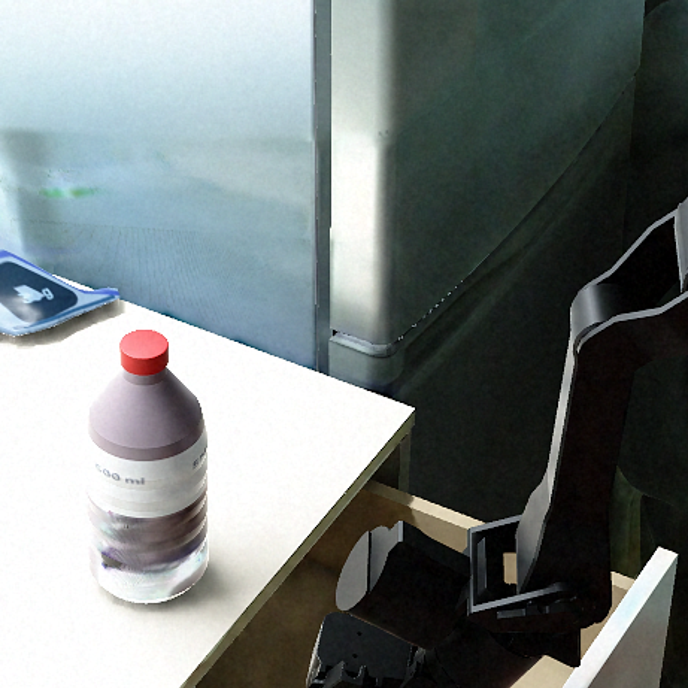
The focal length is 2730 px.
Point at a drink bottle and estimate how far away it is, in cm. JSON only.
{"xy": [145, 538], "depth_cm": 173.1}
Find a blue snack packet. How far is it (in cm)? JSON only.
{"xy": [35, 293], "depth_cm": 197.5}
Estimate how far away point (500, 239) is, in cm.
211.1
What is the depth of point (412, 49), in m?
1.870
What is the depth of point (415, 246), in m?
1.979
